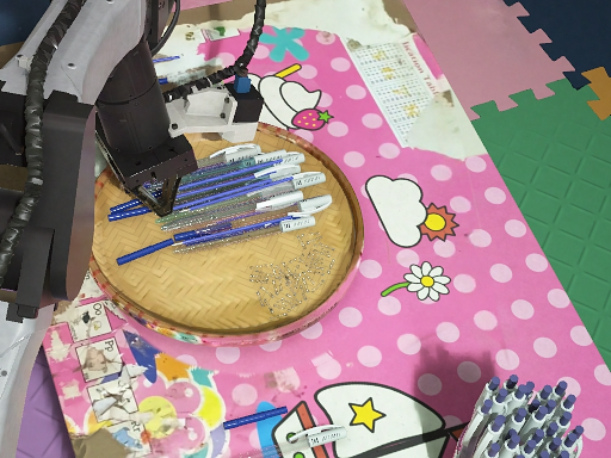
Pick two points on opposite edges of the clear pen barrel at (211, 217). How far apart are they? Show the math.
True size ≈ 14.2 cm
Endpoints: (162, 231), (302, 194)
Size in the image = √((302 − 162)² + (231 − 194)²) = 145 px
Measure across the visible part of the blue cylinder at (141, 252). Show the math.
True size ≈ 5.7 cm
Endpoints: (117, 262), (172, 240)
Size in the image = √((172 − 117)² + (262 − 240)²) = 59 px
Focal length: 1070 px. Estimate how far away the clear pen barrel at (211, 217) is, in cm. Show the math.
Distance = focal length × true size / size in the image = 1070 × 14.2 / 145 = 104.8 cm
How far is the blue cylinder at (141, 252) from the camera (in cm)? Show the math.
Distance = focal length × true size / size in the image = 1070 × 5.7 / 59 = 103.4 cm
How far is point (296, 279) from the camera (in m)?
1.013
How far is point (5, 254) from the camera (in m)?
0.624
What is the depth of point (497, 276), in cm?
104.2
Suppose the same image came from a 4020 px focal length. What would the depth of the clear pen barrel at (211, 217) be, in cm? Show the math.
Distance = focal length × true size / size in the image = 4020 × 14.2 / 145 = 393.7 cm
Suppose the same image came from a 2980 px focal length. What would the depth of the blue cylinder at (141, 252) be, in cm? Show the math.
Distance = focal length × true size / size in the image = 2980 × 5.7 / 59 = 287.9 cm
